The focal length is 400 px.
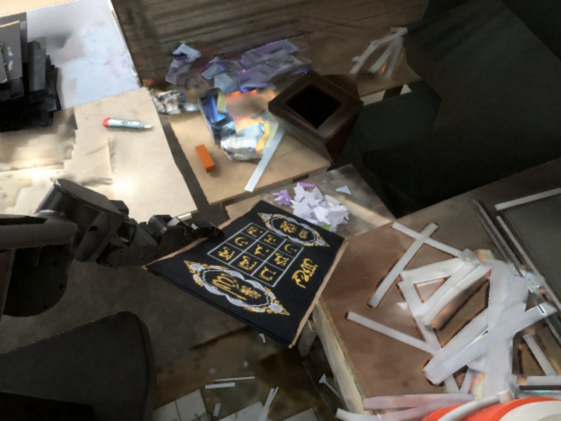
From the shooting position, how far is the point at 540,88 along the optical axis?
1.521m

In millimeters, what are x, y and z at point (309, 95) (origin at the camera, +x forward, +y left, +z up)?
(1277, -93, 367)

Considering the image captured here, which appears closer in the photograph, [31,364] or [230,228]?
[230,228]

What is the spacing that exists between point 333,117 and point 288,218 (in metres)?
0.359

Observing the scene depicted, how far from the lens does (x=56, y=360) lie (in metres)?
1.482

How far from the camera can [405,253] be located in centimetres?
110.5

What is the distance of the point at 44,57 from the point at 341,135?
1038 mm

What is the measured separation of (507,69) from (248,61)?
3.292ft

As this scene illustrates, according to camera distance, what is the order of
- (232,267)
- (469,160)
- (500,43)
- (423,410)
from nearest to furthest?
(232,267), (423,410), (469,160), (500,43)

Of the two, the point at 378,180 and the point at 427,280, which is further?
the point at 378,180

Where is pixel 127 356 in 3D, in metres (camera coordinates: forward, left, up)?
(1.496, 0.570, -0.544)

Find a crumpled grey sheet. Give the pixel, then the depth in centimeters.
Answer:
(165,103), 137.0 centimeters

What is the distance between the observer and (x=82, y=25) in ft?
5.101

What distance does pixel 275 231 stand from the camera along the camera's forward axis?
1001 mm

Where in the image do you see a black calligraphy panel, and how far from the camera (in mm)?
(271, 286), 747 mm

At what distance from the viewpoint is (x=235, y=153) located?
51.09 inches

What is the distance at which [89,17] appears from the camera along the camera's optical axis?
1.579 metres

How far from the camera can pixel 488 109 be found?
1453 millimetres

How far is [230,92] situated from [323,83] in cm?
35.5
